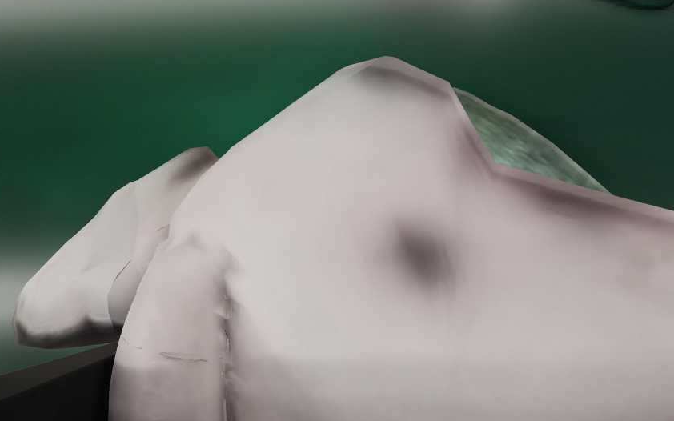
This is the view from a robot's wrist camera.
- What's nearer the camera in this picture, the spot at pixel 535,5 or the spot at pixel 415,178?
- the spot at pixel 415,178
- How far off is the spot at pixel 62,63 from whoever took this picture?
- 19.7 cm
- Quick one: depth of the spot at pixel 262,181?
- 6.4 cm
- Can you tell how far the spot at pixel 159,141 is from the camera?
- 19.1 cm
- At what distance from the camera does the spot at pixel 399,74 appear?
- 7.4 cm
- depth of the spot at pixel 102,274
- 7.0 cm
